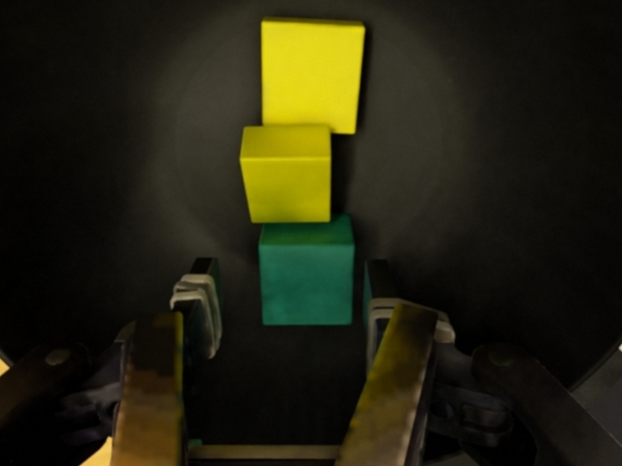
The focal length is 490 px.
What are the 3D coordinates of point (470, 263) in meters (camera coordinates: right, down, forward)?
(0.057, 0.011, 0.174)

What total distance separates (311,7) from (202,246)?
0.303ft

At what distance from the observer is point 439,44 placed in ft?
0.474

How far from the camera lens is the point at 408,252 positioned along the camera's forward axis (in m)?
0.185

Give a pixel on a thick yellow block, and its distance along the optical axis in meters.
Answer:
[287, 190], 0.151 meters

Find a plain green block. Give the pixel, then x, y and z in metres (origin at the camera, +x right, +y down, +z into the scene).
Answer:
(313,292), at (0.001, 0.020, 0.162)

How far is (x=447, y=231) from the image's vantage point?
0.178 meters

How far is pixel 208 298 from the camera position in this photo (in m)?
0.137

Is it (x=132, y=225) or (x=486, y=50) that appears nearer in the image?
(x=486, y=50)

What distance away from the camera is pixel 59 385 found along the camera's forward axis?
104 millimetres

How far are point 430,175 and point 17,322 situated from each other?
13.4cm

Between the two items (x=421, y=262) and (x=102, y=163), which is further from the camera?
(x=421, y=262)

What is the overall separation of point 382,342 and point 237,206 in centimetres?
9.2

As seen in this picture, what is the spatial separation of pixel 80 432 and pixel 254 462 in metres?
0.049

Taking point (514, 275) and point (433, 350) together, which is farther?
point (514, 275)

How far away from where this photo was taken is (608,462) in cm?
8.3

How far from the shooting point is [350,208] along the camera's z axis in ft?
0.579

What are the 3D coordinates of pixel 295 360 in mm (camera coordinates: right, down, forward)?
(-6, 49, 186)

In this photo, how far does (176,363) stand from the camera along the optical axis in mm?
95
